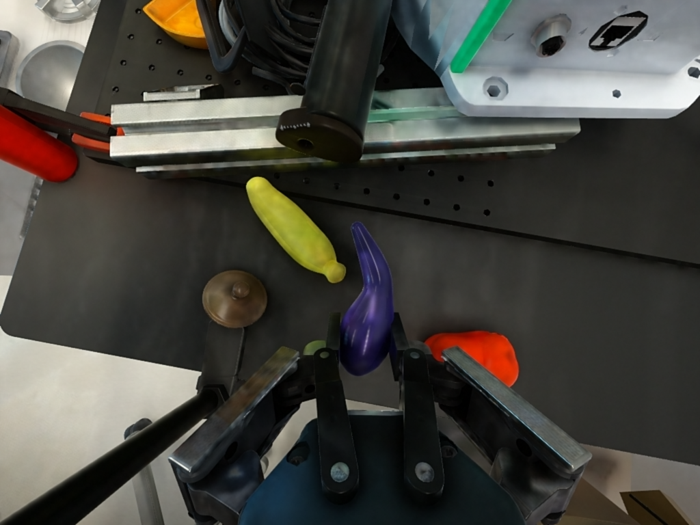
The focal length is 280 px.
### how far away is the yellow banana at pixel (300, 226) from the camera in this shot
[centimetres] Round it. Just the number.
21

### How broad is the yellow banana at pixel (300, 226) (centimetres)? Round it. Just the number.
3

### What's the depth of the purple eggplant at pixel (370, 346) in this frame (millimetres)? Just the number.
156

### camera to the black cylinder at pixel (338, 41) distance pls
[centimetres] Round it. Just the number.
16

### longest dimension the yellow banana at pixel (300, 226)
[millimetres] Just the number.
97

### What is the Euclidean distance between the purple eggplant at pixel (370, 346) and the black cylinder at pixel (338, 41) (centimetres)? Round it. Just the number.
17

